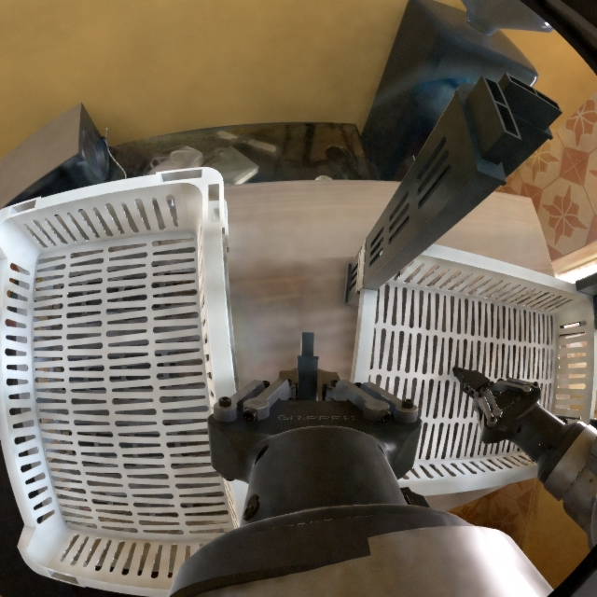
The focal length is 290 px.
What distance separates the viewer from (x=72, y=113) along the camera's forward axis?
52.0 cm

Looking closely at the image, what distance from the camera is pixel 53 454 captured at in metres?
0.225

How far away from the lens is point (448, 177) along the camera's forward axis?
4.60 inches

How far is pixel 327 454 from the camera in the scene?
0.227 ft

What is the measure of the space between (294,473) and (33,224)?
361 mm

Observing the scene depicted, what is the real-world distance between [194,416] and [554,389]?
1.794 ft

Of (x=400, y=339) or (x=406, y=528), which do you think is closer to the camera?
(x=406, y=528)

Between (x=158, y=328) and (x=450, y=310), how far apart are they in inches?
15.14

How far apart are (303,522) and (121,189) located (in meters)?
0.294

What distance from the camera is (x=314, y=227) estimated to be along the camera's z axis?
0.386m

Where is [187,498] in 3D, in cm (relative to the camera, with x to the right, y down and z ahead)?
(-12.2, 21.9, 25.1)

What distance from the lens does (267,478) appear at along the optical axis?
0.218 feet

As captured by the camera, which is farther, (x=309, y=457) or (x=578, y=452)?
(x=578, y=452)

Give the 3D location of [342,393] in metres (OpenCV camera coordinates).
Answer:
(0.023, 0.049, 0.144)

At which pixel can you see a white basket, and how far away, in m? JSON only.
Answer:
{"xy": [173, 185], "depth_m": 0.243}

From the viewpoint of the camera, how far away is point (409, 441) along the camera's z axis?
4.02 inches

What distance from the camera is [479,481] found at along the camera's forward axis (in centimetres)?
26.5
